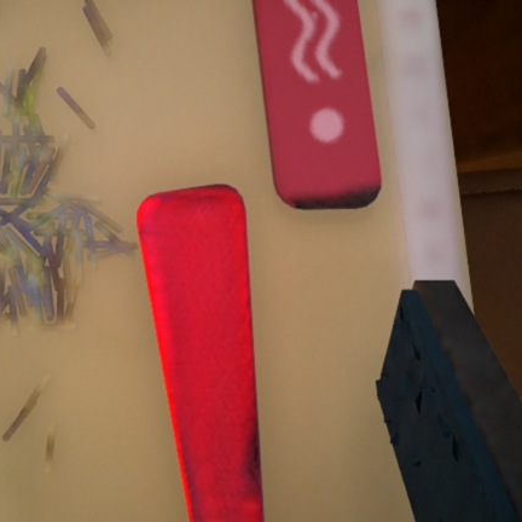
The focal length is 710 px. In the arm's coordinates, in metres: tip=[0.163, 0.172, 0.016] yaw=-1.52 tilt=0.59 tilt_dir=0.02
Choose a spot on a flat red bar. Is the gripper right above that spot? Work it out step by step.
Flat red bar: pixel (325, 87)
Spot straight below the gripper: (166, 318)
Gap right in the image ~ 0.031 m
Gap up in the image ~ 0.045 m
Image right, in the arm's axes = (cos(yaw), sin(yaw)) = (cos(-1.52), sin(-1.52)) = (0.051, -0.999)
Image up, in the arm's axes = (-sin(yaw), cos(yaw)) = (0.999, 0.051)
Move = gap right * image right + gap up * image up = 0.031 * (0.051, -0.999) + 0.045 * (0.999, 0.051) = (0.047, -0.029) m
New position = tip + move = (0.163, 0.172) + (0.047, -0.029) = (0.210, 0.143) m
Length of the move = sqrt(0.047**2 + (-0.029)**2) = 0.055 m
Lined up (within 0.02 m)? 0.055 >= 0.02, so no
